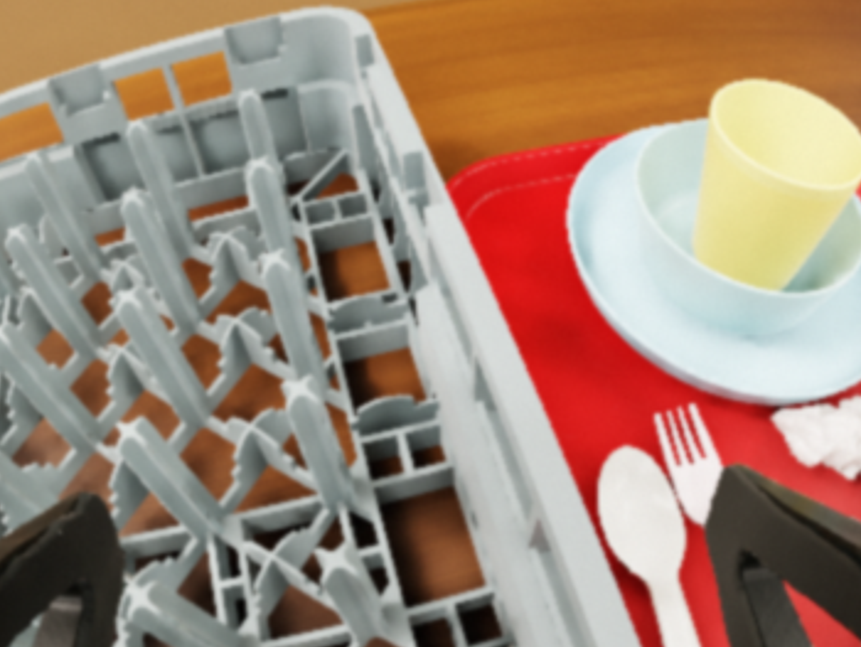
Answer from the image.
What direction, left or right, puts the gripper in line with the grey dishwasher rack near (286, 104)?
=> left
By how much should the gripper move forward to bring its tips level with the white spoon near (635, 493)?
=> 0.121 metres
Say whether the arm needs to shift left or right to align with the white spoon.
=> right
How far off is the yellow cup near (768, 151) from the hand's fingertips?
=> 0.297 metres
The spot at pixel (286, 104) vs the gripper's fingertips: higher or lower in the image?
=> higher
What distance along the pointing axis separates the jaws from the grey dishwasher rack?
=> 0.311 metres
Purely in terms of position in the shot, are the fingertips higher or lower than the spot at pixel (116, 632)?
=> higher
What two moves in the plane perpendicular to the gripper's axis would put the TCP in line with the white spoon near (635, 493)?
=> right by 0.094 metres, down by 0.108 metres
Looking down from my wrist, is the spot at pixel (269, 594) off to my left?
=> yep
